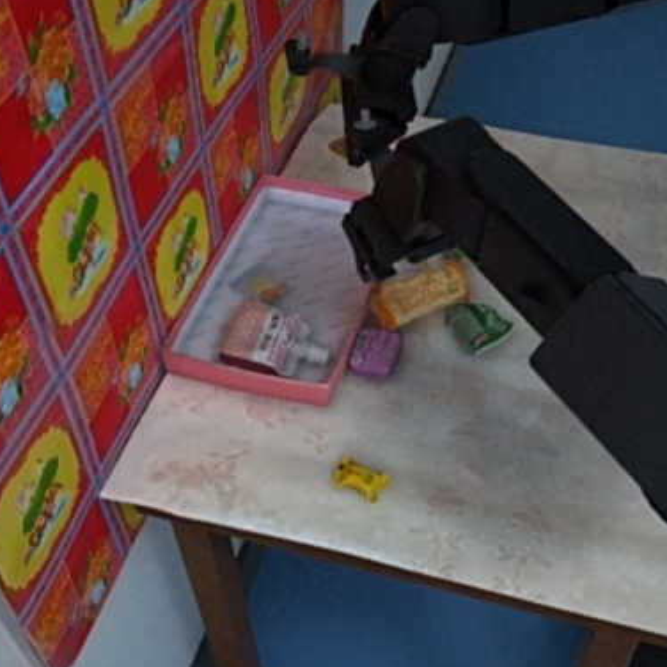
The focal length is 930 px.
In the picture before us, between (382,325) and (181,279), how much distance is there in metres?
0.208

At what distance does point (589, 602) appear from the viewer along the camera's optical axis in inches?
29.79

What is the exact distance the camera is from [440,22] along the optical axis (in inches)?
35.00

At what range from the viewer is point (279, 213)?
1.101 metres

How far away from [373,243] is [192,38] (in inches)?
9.96

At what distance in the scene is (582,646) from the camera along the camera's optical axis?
89.0cm

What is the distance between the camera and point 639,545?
789 mm

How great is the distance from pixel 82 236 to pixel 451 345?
39.5 cm

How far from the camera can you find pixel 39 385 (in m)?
0.714

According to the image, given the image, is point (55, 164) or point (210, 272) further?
point (210, 272)

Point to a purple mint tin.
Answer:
(382, 359)

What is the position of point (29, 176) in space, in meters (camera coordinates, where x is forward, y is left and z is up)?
(0.648, 0.207, 0.107)

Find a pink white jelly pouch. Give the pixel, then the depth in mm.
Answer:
[272, 334], 929 mm

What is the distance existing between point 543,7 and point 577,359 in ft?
1.473

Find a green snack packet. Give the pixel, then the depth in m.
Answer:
(472, 321), 0.941 m

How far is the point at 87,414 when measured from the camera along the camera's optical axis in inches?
31.39

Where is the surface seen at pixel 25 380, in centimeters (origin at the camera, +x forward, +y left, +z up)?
(69.4, 22.5, -3.5)

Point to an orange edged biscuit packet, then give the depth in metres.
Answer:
(435, 288), 0.976 metres

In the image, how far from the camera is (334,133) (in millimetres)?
1207
